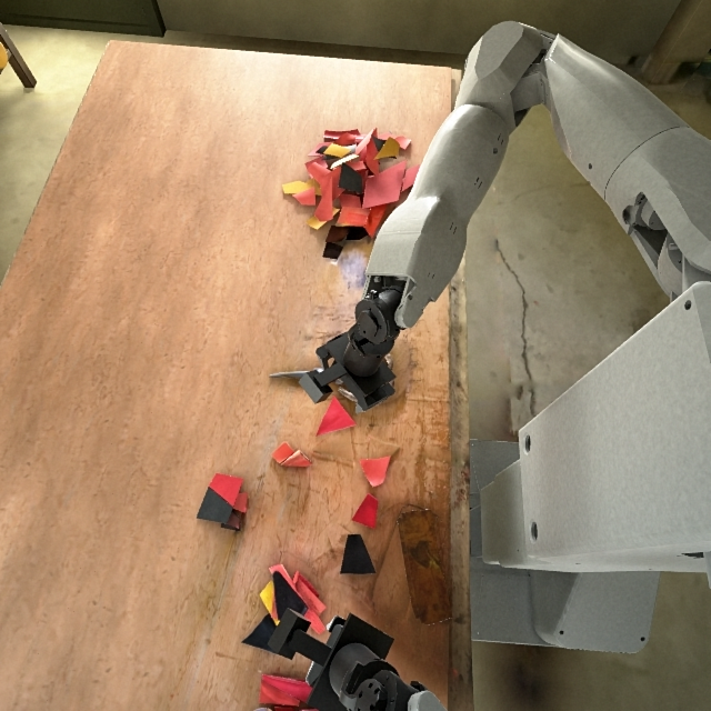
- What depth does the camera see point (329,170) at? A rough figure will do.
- 110 centimetres
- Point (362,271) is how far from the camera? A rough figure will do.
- 103 centimetres
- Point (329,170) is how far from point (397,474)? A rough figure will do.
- 67 centimetres
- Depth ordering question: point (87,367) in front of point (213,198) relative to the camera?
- yes
